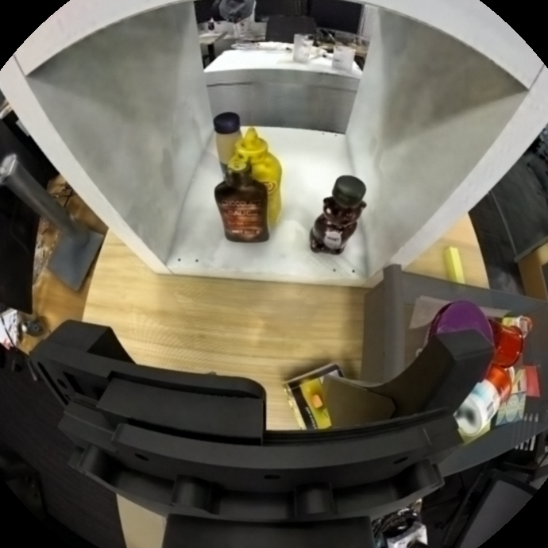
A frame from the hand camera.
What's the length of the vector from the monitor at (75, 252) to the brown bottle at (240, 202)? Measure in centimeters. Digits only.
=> 62.9
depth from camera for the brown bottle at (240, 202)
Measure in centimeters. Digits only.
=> 28.0
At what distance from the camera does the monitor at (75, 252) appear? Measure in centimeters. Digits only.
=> 54.2
